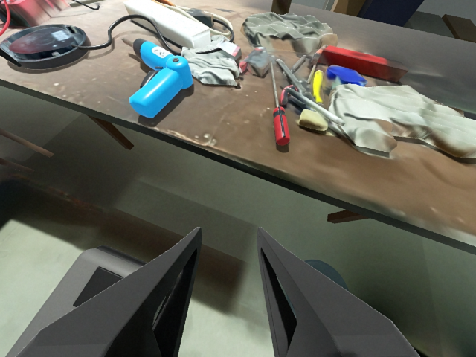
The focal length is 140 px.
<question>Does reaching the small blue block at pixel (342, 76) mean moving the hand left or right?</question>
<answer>From what I can see, right.</answer>
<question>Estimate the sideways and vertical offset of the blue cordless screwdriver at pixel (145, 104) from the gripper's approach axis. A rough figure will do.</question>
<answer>It's 5 inches to the left and 4 inches up in the gripper's frame.</answer>
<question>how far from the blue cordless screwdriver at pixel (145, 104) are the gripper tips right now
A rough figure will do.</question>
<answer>9 inches in a straight line.</answer>
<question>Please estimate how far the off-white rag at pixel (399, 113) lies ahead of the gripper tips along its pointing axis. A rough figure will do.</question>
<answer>Roughly 7 inches.</answer>
